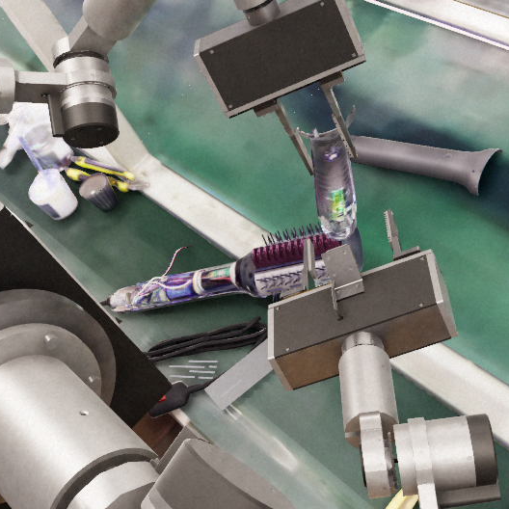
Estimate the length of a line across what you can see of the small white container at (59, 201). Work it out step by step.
Actual size: about 5.5 cm
Edges: (37, 206), (68, 185)
Size in pixels = sqrt((68 - 37)^2 + (206 - 185)^2) = 37 px
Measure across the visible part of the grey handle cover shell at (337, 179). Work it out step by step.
Actual size: about 4.3 cm
Edges: (314, 185), (352, 176)
Size in pixels = sqrt((352 - 314)^2 + (185 - 176)^2) = 39 px
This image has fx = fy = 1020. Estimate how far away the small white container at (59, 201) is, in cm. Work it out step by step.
Distance = focal length * actual size / size in pixels = 1020 * 5.5 / 37 = 151.6 cm
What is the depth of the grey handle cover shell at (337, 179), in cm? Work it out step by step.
Distance = focal length * actual size / size in pixels = 1020 * 4.3 / 39 = 112.5 cm
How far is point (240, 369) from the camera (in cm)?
123.0
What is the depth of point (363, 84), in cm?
148.3
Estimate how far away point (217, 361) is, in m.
1.253
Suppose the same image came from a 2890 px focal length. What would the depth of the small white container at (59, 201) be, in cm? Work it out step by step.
Distance = focal length * actual size / size in pixels = 2890 * 5.5 / 37 = 429.6 cm
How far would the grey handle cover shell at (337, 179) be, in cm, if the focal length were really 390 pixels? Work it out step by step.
Distance = focal length * actual size / size in pixels = 390 * 4.3 / 39 = 43.0 cm
